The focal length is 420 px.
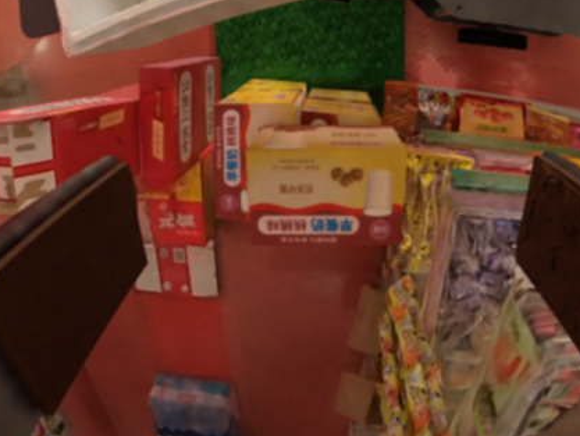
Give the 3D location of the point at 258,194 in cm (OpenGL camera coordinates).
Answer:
(-5.5, 4.1, -71.6)

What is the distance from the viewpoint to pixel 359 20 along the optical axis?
43.03 inches

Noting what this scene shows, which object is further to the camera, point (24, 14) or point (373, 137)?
point (373, 137)

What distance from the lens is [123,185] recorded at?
81mm

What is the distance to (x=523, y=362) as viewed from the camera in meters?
0.276

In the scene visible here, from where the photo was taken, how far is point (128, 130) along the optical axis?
848 millimetres

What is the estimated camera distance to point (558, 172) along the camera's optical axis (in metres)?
0.067

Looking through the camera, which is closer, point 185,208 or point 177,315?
point 185,208

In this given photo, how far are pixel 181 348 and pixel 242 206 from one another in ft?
3.331

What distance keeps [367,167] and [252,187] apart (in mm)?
198

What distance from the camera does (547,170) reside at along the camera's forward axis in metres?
0.071

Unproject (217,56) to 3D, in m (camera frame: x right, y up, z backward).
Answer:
(-0.222, 0.484, -1.183)

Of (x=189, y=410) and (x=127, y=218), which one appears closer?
(x=127, y=218)

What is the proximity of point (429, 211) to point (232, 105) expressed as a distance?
0.458 metres

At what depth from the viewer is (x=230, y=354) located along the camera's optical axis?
5.490 feet

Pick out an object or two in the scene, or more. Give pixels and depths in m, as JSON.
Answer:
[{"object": "yellow snack strip", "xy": [392, 385], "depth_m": 0.655}, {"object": "red carton", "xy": [162, 126], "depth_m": 0.880}, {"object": "yellow milk drink box", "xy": [349, 201], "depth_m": 0.706}]

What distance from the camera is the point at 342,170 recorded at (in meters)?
0.687

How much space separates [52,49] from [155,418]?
1536 millimetres
